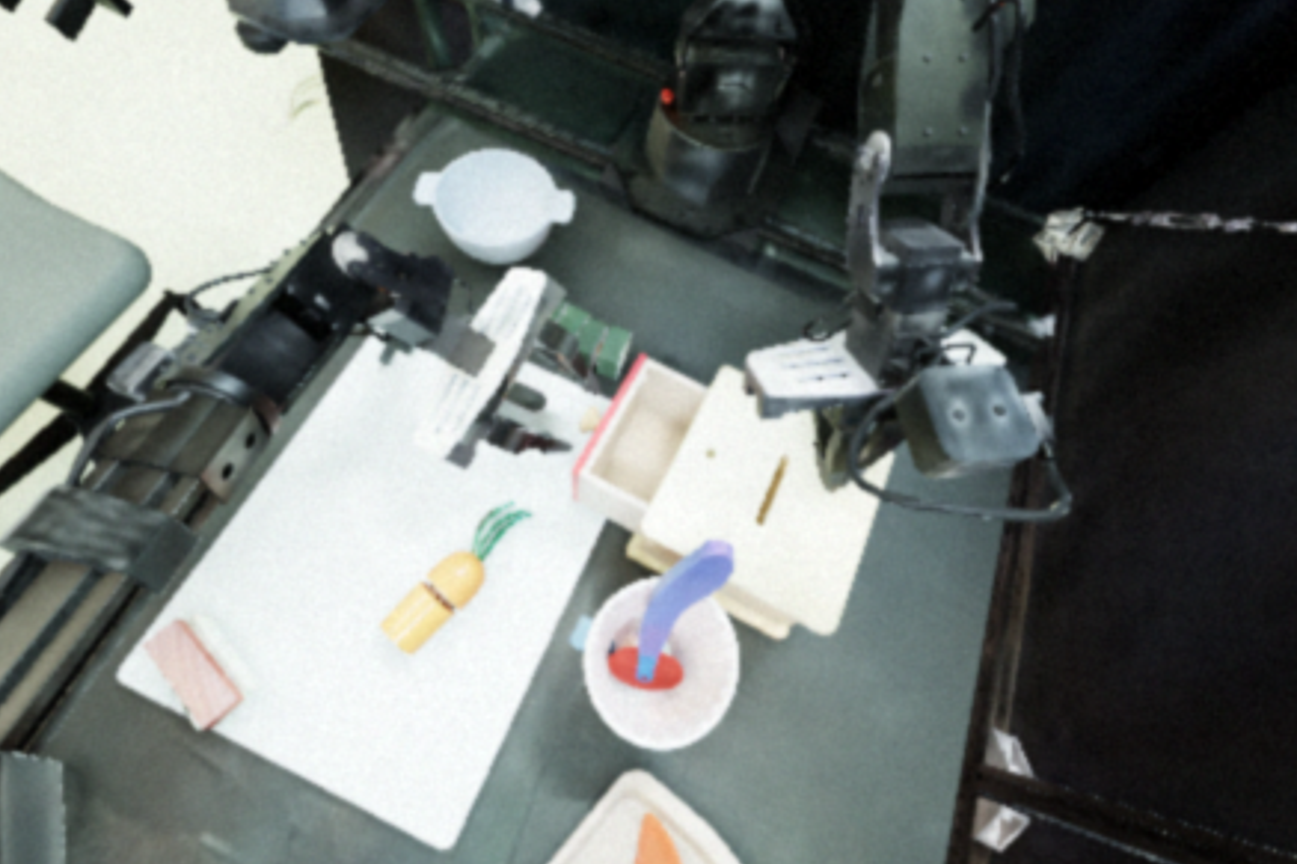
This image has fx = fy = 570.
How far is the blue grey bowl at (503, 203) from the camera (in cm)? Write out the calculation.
Actual span ≈ 12.6 cm
Edge pixels: (457, 157), (538, 246)
Apparent span = √((538 - 457)² + (246 - 157)²) = 120 px
Depth = focal length × actual span / apparent span = 570 × 12.6 / 120 = 59.9 cm
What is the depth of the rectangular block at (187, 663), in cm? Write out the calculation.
Actual span ≈ 7.8 cm
Edge pixels: (161, 629), (225, 715)
Apparent span = √((225 - 161)² + (715 - 629)²) = 107 px
Depth = focal length × actual span / apparent span = 570 × 7.8 / 107 = 41.6 cm
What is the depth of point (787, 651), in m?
0.481
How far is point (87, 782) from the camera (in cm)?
39.9
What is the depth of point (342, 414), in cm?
51.3
